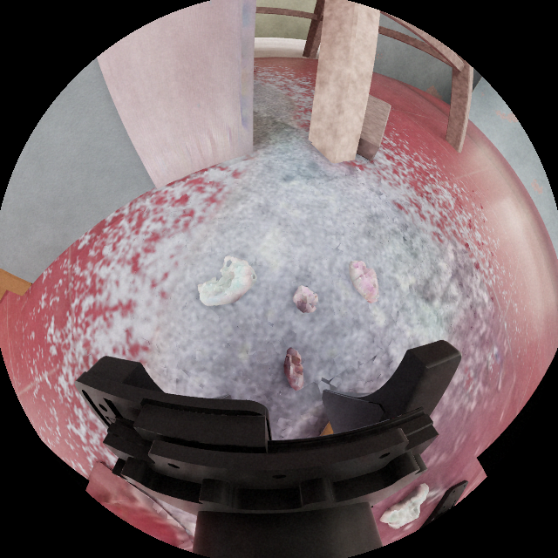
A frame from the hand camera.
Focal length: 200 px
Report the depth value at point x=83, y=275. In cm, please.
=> About 17.2 centimeters
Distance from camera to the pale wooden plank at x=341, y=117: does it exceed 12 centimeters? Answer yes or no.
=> Yes
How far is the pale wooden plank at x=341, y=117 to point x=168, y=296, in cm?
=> About 31.6 centimeters
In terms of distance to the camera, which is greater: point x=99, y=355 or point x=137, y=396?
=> Point x=99, y=355
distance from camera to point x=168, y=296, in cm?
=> About 17.4 centimeters
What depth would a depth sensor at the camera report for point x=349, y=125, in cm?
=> About 21.6 centimeters
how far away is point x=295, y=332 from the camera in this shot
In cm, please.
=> About 17.8 centimeters
